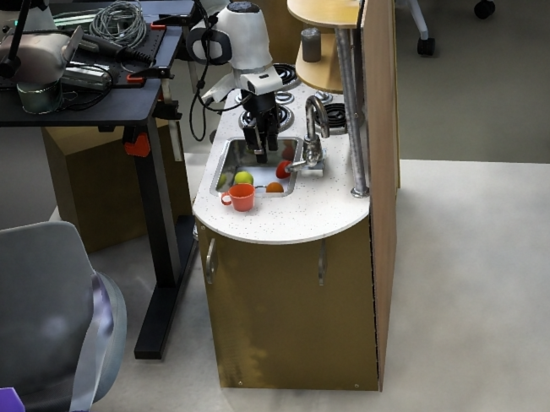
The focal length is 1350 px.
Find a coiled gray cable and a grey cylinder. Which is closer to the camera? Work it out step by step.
Coiled gray cable: at (102, 12), depth ≈ 328.3 cm
Grey cylinder: at (308, 47), depth ≈ 290.9 cm
Comparison: 290.9 < 328.3
Answer: grey cylinder
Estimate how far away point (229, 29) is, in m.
2.855
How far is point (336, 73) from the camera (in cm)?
288.2
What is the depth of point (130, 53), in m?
3.161
